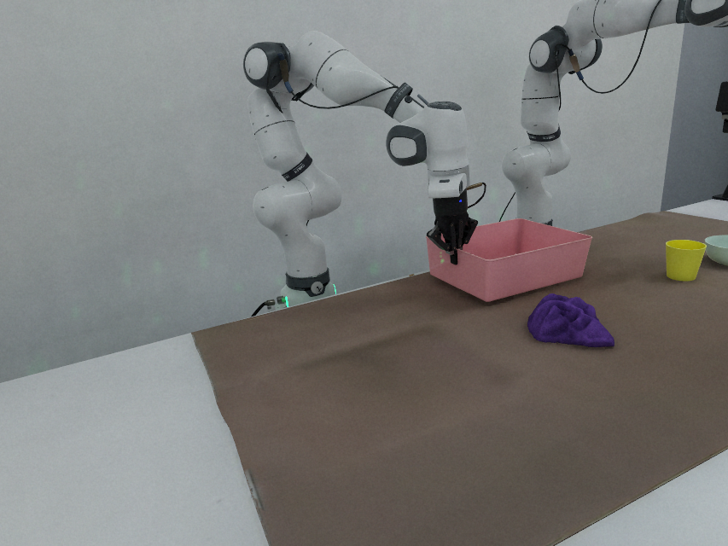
> Could you estimate how far the purple cloth at (552, 317) is from the camera, in inches? Number only.
37.3
> How much distance separates the camera from the yellow cup at (680, 261), in inches? Number only.
45.1
> Along the viewing direction, how far away is the spot at pixel (577, 410), in inches? Number only.
29.4
> is the camera less than 40in away from the spot at pixel (626, 445)
yes
